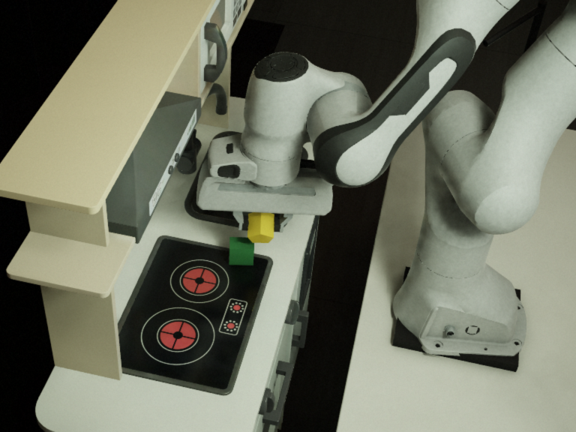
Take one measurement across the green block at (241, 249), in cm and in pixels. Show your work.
Physical size ≈ 4.4 cm
Opposite edges: (241, 264), (242, 237)
Size in pixels = √((242 − 241)² + (264 − 237)²) = 27 px
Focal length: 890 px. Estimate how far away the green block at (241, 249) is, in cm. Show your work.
Distance = focal length × physical size ÷ size in pixels = 890 × 4.4 ÷ 27 = 145.0 cm
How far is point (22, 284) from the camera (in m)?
2.068
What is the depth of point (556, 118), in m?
1.175
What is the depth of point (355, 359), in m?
1.432
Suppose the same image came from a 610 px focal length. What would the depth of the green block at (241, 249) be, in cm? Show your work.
Distance = focal length × physical size ÷ size in pixels = 610 × 4.4 ÷ 27 = 99.4 cm
